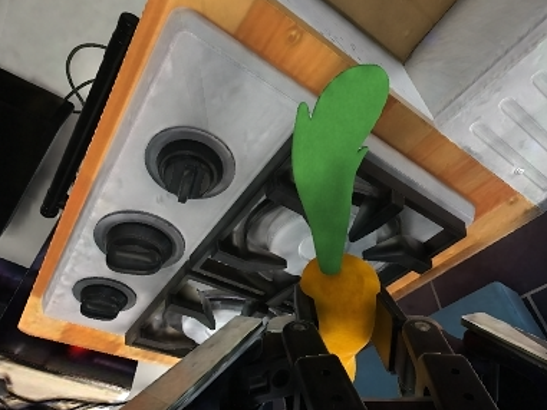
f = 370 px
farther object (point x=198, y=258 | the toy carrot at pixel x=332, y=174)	Point x=198, y=258.
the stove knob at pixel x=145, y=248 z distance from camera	236 mm.
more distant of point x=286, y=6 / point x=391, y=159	Point x=391, y=159.
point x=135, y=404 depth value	80 mm.
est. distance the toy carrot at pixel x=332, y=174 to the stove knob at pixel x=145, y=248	147 mm.
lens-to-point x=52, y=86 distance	803 mm.
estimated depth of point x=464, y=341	115 mm.
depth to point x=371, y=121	134 mm.
